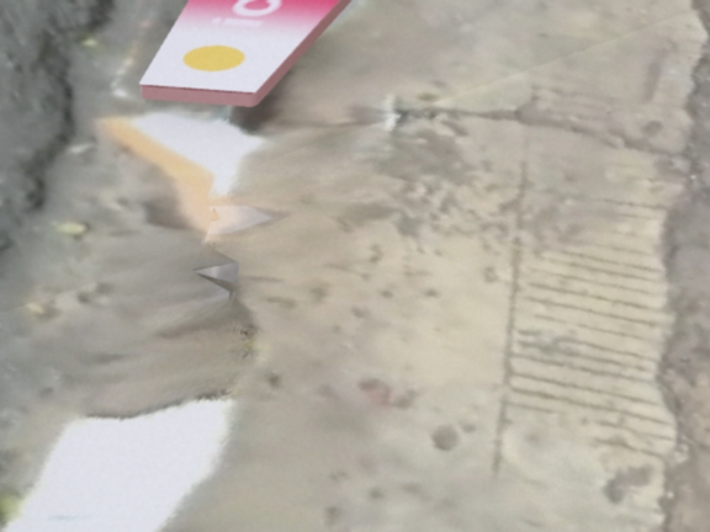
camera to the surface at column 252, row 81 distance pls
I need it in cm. 109.9
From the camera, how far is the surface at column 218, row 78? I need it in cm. 110.7
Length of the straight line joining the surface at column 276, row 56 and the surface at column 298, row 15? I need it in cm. 4.0
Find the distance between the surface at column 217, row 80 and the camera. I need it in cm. 110.6
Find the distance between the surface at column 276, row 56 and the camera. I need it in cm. 110.7
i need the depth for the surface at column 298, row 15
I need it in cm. 112.6
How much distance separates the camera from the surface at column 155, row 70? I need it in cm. 112.4
